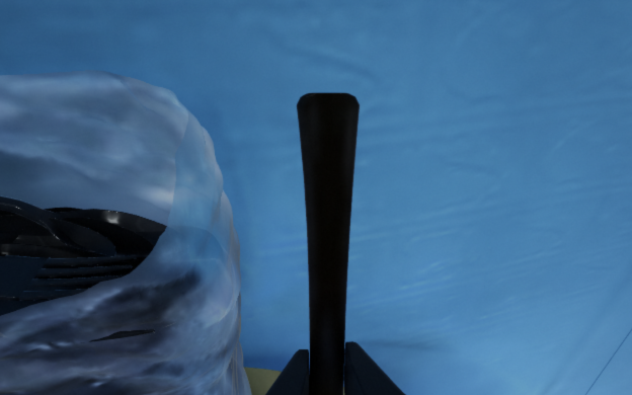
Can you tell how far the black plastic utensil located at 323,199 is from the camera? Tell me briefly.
About 8.6 cm from the camera.
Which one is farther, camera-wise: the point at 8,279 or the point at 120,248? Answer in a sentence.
The point at 120,248 is deeper.
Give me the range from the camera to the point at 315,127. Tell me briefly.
About 8.2 cm.
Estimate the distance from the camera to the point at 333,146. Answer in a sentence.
The camera is 8.3 cm from the point at 333,146.
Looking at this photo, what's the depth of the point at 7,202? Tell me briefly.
14.0 cm.
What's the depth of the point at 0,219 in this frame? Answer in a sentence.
That's 14.2 cm.
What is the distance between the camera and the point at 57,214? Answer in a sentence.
I'd say 15.0 cm.
